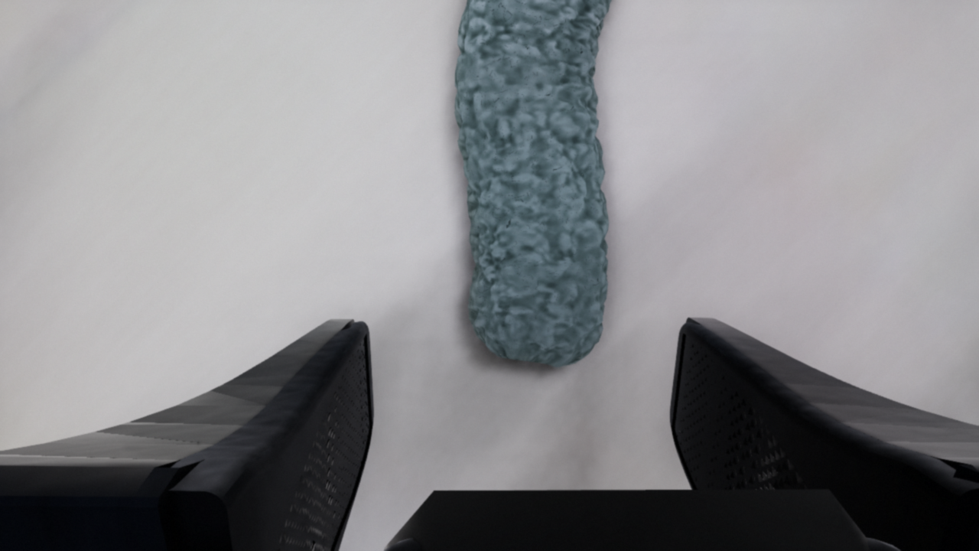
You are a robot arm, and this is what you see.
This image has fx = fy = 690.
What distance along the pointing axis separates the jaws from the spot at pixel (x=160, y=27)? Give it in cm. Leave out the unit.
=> 7.0
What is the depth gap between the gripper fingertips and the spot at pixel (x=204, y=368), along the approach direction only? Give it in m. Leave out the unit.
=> 0.040
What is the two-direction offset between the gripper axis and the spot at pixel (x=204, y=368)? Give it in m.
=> left: 0.076, down: 0.022
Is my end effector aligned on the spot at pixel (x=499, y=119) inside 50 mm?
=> Yep.
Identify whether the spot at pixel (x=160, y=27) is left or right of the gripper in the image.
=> left
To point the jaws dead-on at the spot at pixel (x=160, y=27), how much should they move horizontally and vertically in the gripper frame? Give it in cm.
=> left: 8.6, up: 5.6
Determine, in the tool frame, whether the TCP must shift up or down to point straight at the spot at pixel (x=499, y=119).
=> up
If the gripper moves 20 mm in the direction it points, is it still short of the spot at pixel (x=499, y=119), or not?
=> Yep.
